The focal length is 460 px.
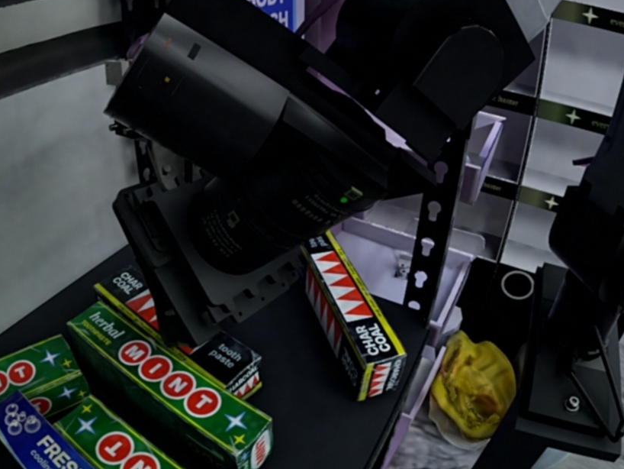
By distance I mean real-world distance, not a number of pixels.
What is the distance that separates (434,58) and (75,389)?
0.335 m

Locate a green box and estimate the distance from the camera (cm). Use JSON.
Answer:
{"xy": [197, 404], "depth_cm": 28.9}

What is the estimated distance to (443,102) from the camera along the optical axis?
6.40 inches

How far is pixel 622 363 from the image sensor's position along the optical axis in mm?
1218

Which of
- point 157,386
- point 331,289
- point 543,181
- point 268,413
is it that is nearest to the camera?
point 157,386

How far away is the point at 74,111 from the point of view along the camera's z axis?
0.405 m

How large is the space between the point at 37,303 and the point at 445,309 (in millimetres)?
639

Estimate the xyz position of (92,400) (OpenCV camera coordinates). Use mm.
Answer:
(-146, 117, 278)

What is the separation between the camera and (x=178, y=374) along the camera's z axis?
308 mm

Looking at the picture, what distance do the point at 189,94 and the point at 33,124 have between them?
303 mm

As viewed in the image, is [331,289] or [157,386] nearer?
[157,386]

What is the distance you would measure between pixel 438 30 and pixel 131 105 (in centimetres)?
11.6

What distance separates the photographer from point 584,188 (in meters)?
0.306

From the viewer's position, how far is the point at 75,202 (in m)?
0.442

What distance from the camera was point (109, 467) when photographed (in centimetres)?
23.9

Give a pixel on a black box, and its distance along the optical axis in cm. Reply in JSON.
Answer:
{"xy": [331, 290], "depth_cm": 39.6}

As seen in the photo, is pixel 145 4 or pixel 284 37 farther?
pixel 145 4

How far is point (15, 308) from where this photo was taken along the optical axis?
1.310 feet

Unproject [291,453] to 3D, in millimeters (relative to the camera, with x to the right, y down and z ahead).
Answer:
(-12, 161, 314)
